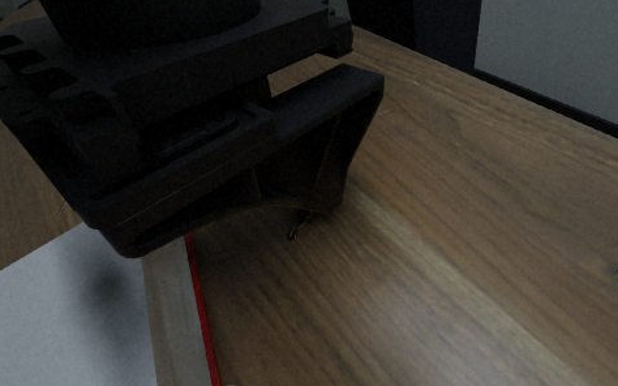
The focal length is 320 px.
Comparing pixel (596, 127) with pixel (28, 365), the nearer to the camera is pixel (28, 365).
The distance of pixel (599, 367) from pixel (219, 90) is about 161 mm.
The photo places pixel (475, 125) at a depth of 187 mm.
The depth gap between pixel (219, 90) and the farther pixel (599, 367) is 24 mm.
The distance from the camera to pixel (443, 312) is 138 mm.
